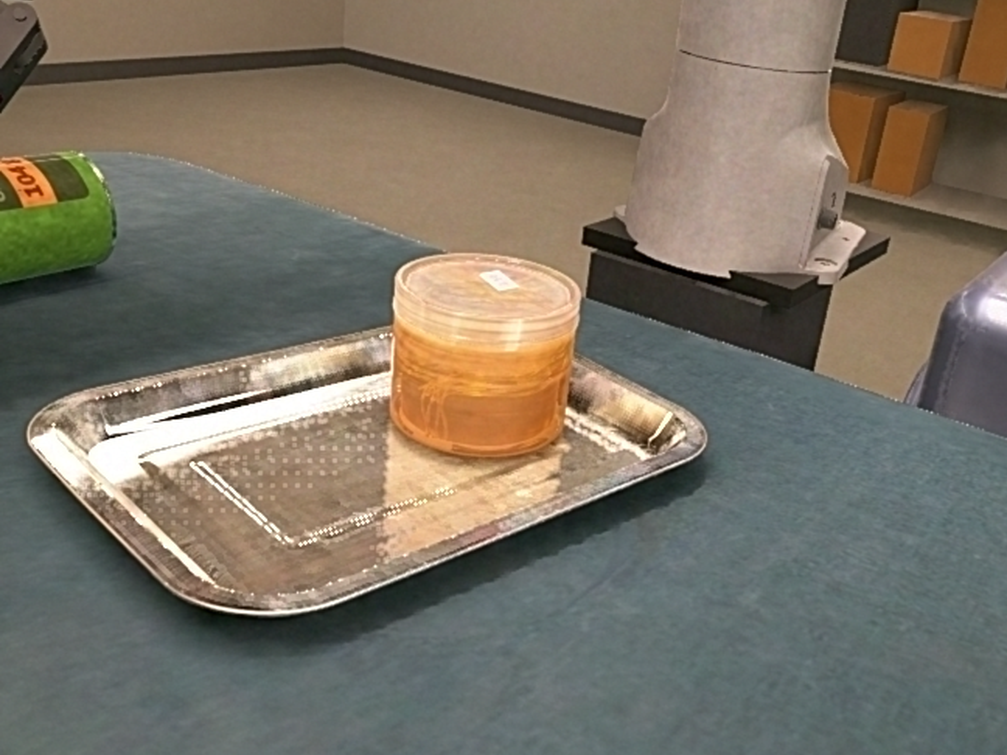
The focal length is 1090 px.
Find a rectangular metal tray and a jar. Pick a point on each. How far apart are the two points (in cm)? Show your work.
Rectangular metal tray: pixel (198, 460), depth ≈ 45.5 cm
Jar: pixel (502, 415), depth ≈ 47.6 cm
Gap in the image plane ≈ 12.7 cm
Depth gap = 47.6 - 45.5 = 2.1 cm
Straight-line distance = √(gap in the image plane² + depth gap²) = √(12.7² + 2.1²) = 12.9 cm
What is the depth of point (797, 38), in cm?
70.9
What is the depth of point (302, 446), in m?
0.477
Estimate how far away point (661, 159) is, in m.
0.774
